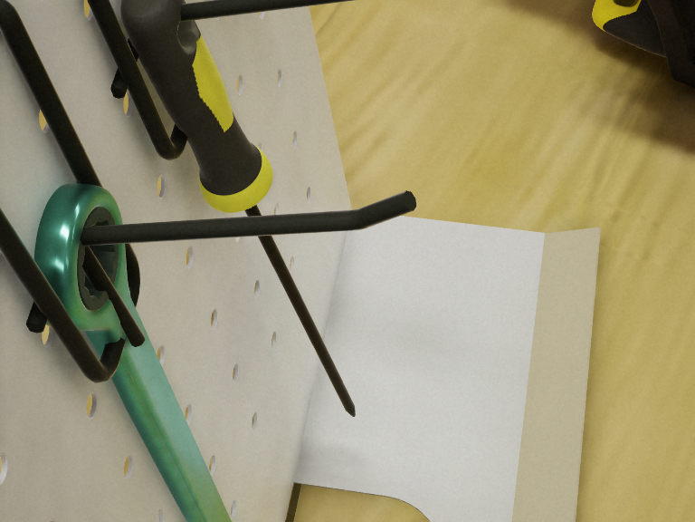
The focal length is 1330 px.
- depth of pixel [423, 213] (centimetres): 47
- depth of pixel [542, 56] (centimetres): 51
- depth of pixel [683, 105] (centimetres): 49
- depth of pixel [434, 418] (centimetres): 42
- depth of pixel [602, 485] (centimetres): 41
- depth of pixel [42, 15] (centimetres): 22
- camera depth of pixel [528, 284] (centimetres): 45
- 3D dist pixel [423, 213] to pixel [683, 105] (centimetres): 11
